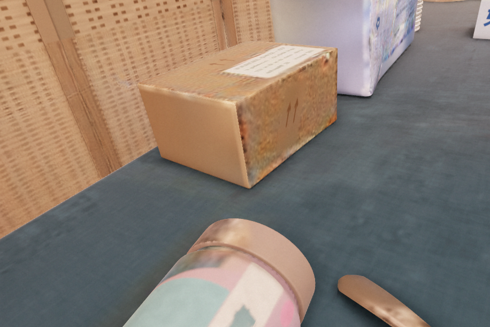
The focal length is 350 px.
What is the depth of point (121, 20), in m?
0.85
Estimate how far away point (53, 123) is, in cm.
80.8
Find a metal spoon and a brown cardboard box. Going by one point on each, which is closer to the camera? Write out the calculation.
Metal spoon: at (382, 307), depth: about 13.4 cm
Brown cardboard box: at (225, 118), depth: about 20.0 cm
Depths: 13.4 < 20.0
Closer to the camera: metal spoon
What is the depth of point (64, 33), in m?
0.76
